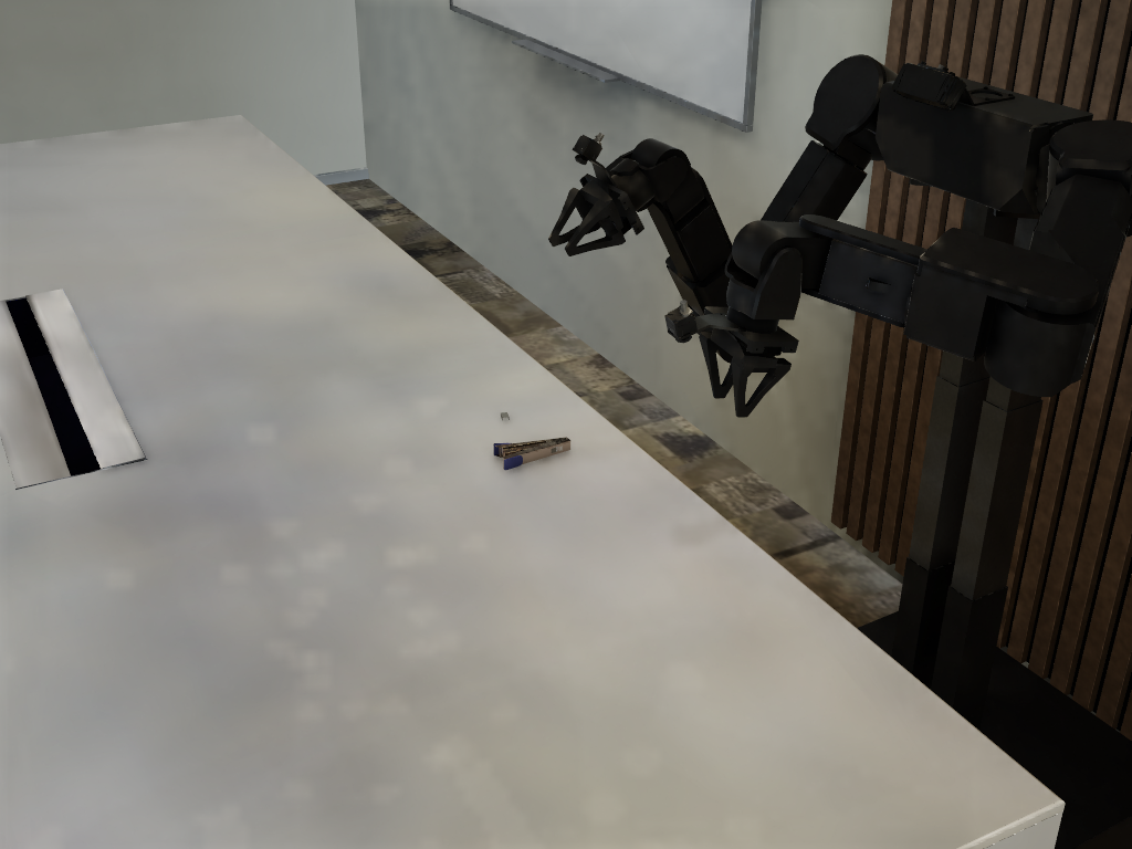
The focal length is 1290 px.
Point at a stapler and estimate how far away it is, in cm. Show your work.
Location: (519, 457)
Edges: (499, 456), (569, 450)
Span in the image = sqrt((569 - 499)**2 + (456 - 450)**2) = 70 px
Real span ~ 8.3 cm
Distance from the camera = focal length * real span / span in the image = 1290 * 8.3 / 70 = 153.0 cm
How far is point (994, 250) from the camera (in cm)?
129.7
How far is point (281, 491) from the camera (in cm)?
146.1
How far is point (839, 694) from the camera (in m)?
1.155
